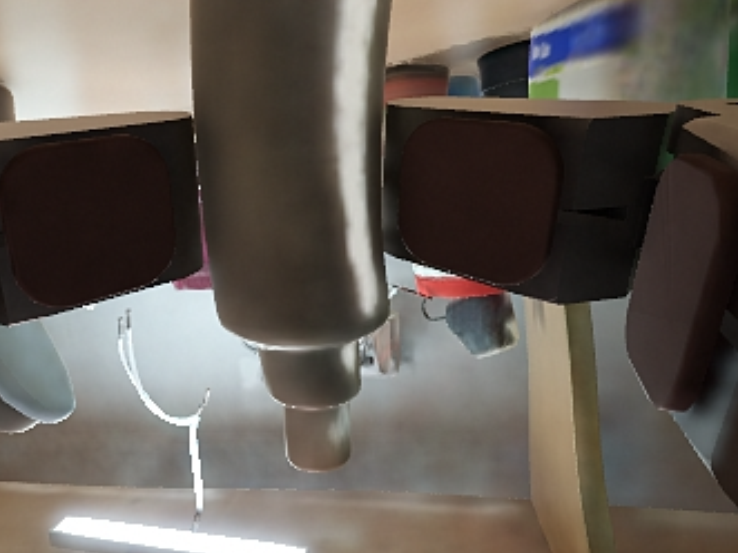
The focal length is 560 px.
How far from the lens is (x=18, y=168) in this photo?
0.081 m

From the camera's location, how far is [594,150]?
3.98 inches

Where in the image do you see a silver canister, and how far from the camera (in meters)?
(304, 10), 0.101 meters

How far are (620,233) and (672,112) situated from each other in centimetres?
2.1

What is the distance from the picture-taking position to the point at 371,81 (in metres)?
0.118

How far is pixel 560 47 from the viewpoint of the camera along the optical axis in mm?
281

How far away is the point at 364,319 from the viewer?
12.0 centimetres

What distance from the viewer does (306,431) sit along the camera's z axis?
13.0 centimetres

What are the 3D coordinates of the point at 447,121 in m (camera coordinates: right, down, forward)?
(0.012, -0.029, 0.110)

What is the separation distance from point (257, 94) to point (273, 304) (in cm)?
4.0

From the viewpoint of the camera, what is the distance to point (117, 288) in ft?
0.328

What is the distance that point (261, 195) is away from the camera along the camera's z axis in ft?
0.349

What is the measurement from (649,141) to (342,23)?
5.6 centimetres

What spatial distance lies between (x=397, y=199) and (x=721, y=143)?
6.1 cm

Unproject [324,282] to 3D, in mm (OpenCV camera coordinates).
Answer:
(-11, 1, 113)

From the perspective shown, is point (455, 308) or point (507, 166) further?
point (455, 308)
